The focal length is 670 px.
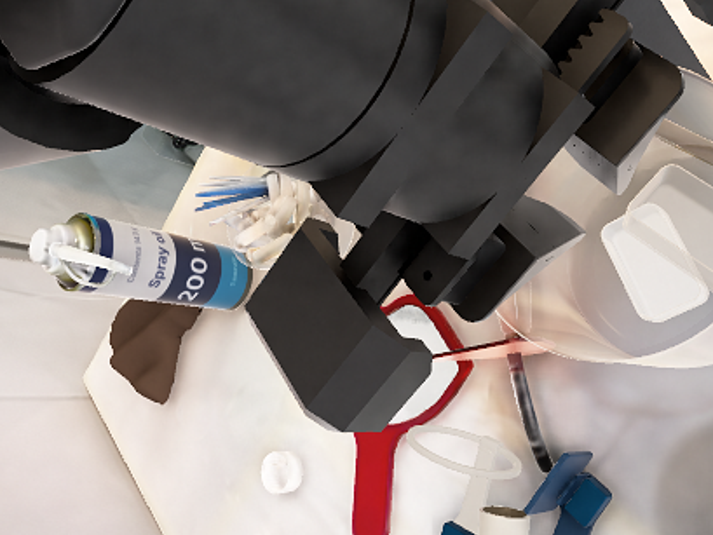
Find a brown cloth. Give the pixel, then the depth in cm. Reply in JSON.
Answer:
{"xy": [156, 345], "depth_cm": 58.5}

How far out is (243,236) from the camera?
1.510 feet

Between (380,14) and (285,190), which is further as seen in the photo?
(285,190)

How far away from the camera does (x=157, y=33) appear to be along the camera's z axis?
0.091m

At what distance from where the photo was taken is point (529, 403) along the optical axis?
354 millimetres

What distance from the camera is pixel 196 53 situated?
0.316ft

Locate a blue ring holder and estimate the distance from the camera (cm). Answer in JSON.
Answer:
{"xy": [593, 497], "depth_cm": 33.3}

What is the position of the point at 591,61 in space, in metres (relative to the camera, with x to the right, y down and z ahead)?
(0.059, -0.052, 0.166)

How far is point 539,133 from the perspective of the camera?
0.154 metres

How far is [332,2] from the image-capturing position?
0.103 m

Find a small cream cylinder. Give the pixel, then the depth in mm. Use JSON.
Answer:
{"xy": [499, 532], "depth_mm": 349}

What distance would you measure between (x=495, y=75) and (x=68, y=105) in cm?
9.0

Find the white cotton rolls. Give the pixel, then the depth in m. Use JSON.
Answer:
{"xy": [285, 206], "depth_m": 0.450}

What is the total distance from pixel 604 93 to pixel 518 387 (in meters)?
0.210

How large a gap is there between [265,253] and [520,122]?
31.1 centimetres

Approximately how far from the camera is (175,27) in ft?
0.301

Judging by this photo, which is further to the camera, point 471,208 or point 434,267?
point 434,267

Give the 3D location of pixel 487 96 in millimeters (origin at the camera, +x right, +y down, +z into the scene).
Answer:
(27, -35, 138)

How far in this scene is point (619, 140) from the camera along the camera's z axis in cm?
17.7

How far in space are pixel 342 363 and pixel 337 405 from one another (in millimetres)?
14

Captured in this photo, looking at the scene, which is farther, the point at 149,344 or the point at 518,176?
the point at 149,344
